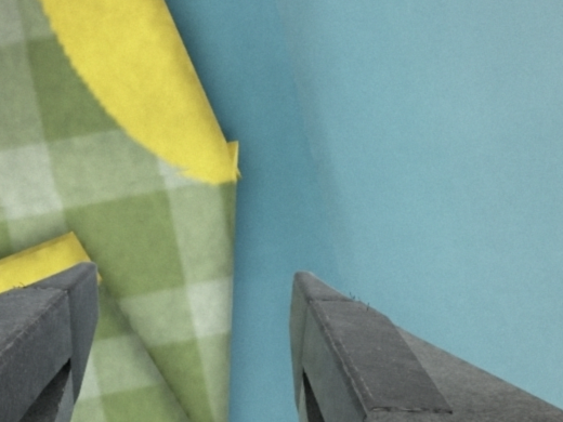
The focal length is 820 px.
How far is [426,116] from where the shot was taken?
216 millimetres

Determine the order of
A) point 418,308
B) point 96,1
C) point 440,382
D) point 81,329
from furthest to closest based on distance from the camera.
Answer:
point 418,308 > point 96,1 > point 81,329 > point 440,382

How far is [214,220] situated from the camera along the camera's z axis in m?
0.21

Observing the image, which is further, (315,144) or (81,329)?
(315,144)

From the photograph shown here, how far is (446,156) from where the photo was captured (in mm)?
218

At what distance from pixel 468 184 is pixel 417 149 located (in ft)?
0.05

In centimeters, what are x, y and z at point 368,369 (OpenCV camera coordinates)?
(1.1, 2.0, 10.8)

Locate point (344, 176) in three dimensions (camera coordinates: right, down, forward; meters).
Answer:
(0.017, -0.009, 0.216)

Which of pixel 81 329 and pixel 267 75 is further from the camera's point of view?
pixel 267 75

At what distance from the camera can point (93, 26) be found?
0.661 feet

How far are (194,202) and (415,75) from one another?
66mm

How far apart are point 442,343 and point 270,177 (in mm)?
64

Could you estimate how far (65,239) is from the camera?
203 mm

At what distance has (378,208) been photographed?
0.715ft

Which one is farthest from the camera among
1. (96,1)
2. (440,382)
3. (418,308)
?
(418,308)

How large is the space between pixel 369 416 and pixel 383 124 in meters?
0.13

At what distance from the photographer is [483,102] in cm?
21.7

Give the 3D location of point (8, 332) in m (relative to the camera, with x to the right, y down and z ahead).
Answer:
(-0.038, 0.017, 0.114)

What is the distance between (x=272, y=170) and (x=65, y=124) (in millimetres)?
54

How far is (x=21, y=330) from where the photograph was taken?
0.380 ft

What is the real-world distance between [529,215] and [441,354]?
115 millimetres

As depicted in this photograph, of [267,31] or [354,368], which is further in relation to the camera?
[267,31]

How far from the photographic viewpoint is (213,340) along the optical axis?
0.21 meters
